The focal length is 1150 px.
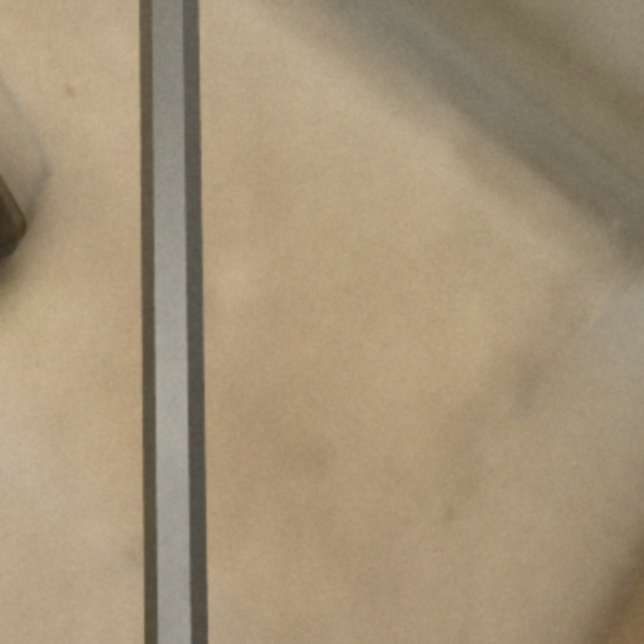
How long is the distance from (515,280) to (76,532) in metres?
0.176

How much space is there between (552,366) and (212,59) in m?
0.160

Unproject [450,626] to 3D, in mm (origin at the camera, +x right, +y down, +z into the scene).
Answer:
(40, 96, 357)

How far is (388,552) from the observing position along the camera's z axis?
0.361 m

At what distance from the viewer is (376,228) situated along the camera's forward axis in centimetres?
40.3

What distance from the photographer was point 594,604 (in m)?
0.371

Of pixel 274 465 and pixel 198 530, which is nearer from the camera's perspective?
pixel 198 530

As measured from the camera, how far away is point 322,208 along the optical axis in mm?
400

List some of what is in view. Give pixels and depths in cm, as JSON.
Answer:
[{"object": "long thin rod", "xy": [171, 163], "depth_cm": 10.7}]

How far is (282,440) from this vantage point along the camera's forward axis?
0.366 m

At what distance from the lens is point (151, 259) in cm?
10.6

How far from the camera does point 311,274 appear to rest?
1.279ft

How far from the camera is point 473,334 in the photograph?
39.7 centimetres

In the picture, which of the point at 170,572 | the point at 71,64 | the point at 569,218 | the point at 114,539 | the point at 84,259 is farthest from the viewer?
the point at 569,218

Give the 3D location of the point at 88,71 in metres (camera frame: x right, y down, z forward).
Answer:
(-0.080, -0.086, 0.396)

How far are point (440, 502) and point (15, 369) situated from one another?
0.465 ft

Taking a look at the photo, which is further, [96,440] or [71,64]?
[71,64]

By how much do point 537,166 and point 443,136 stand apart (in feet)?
0.121
